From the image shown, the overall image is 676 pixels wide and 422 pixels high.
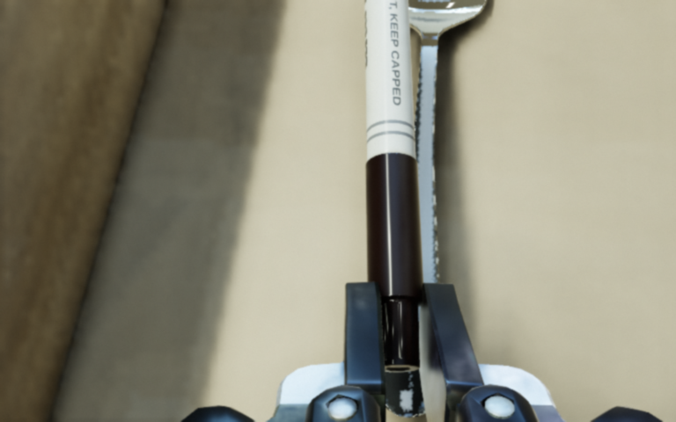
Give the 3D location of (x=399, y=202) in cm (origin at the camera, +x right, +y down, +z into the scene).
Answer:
(1.4, -0.2, 15.4)

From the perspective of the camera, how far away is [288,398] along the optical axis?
0.387 ft

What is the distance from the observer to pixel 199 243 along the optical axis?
0.201 m

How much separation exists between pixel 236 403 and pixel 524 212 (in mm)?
98

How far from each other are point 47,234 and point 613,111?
167mm

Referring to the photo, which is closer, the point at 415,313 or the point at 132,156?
the point at 415,313

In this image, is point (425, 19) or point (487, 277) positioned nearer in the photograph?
point (487, 277)

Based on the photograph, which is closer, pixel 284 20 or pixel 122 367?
pixel 122 367

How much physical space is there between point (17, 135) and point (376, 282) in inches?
3.48

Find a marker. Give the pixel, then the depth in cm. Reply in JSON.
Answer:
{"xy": [382, 120], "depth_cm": 16.3}

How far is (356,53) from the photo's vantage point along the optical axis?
0.732 ft

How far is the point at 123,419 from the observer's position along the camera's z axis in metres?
0.184

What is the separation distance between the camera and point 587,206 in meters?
0.199

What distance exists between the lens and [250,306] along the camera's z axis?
0.635 ft

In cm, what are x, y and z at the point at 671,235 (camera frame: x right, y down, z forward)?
(9.5, 0.7, 19.5)

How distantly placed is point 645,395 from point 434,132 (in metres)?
0.092

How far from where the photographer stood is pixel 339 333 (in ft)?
0.621

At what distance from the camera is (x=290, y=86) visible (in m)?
0.220
